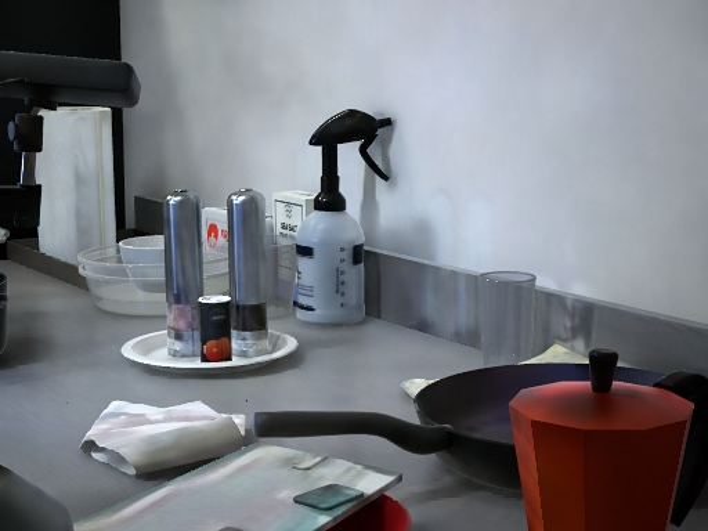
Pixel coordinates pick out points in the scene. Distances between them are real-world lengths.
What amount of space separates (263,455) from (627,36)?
2.254ft

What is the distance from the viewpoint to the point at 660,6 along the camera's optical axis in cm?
154.4

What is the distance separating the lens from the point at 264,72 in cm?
228.0

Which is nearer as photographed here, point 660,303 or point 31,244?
point 660,303

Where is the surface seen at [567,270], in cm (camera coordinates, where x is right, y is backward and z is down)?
(26.6, -171.7, 0.6)

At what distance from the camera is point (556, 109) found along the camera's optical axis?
1703mm

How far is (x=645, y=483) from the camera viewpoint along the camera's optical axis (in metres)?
0.742

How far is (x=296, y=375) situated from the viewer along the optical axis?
1724 millimetres

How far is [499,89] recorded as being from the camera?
1.788m

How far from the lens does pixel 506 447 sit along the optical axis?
1244 mm

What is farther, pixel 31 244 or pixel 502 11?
pixel 31 244

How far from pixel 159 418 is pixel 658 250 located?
0.596 metres

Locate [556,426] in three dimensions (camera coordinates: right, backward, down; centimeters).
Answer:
(10.9, -74.0, 8.6)

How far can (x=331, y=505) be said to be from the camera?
3.588 ft

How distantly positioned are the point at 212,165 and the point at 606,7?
1.022 metres

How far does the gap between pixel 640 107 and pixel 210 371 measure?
0.613 metres
